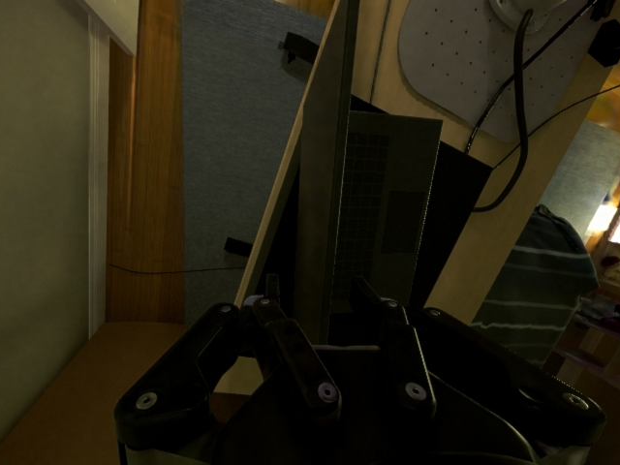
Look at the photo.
Determine whether the laptop seen at (371, 219) is positioned at a distance of less than 200 mm from the camera.
nope
What's the as-the-crow-flies distance from the spot at (288, 461) to the laptop seen at (371, 219)?
373 mm
Which one is more in the foreground, the spot at (288, 461) or the spot at (503, 390)?
the spot at (288, 461)
Let me know the depth of the spot at (516, 4).
467 mm
How far off is the spot at (50, 200) from the spot at (503, 390)?
1214 mm
Is the spot at (96, 204) less than 550 mm out from the lens?
nope
In three-dimensional space, how far apart are the spot at (516, 4) and the spot at (96, 204)?
1526 mm
